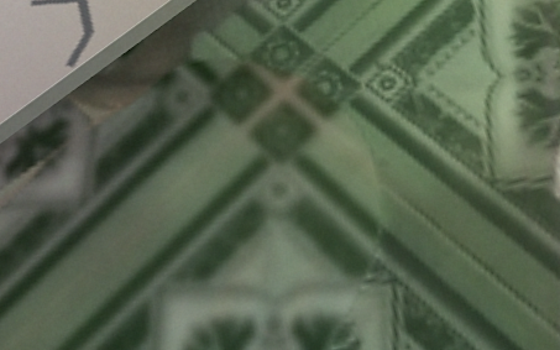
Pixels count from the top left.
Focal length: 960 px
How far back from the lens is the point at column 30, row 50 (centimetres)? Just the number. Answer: 42.6
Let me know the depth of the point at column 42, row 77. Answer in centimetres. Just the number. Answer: 41.9
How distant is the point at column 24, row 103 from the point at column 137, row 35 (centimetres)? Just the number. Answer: 5.8
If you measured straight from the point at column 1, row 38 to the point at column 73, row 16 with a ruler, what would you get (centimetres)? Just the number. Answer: 3.5
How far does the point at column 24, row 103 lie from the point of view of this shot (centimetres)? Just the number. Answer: 41.5
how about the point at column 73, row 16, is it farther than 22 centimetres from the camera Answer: yep
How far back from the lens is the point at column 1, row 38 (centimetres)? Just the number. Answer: 43.1
